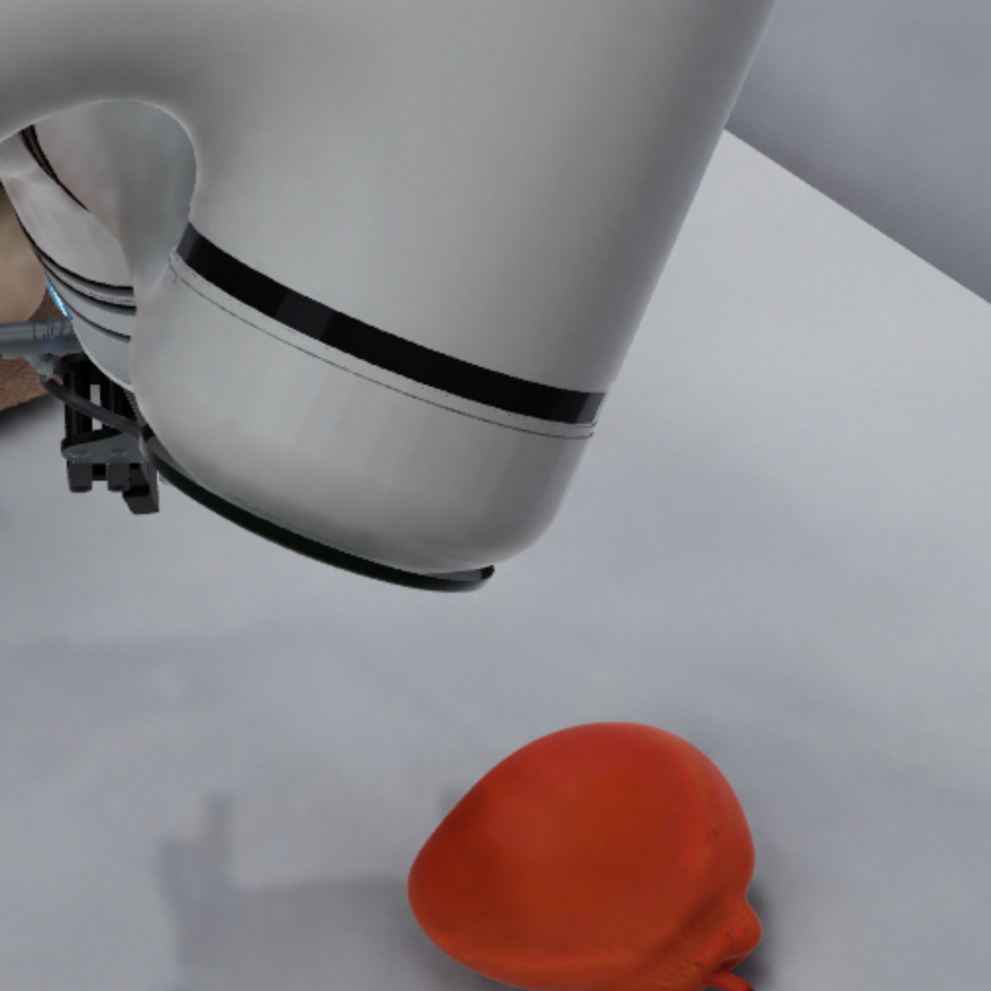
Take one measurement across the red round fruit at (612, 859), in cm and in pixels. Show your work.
Actual span ≈ 9.1 cm
Opposite edges: (419, 851), (755, 866)
Span in pixels = √((755 − 419)² + (866 − 851)²) = 336 px
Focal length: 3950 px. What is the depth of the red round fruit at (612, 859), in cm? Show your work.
Depth = focal length × actual span ÷ span in pixels = 3950 × 9.1 ÷ 336 = 107.0 cm
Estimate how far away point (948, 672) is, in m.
1.170
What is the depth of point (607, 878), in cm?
104.4
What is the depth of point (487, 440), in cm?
55.8
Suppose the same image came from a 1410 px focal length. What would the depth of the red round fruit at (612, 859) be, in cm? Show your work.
Depth = focal length × actual span ÷ span in pixels = 1410 × 9.1 ÷ 336 = 38.2 cm
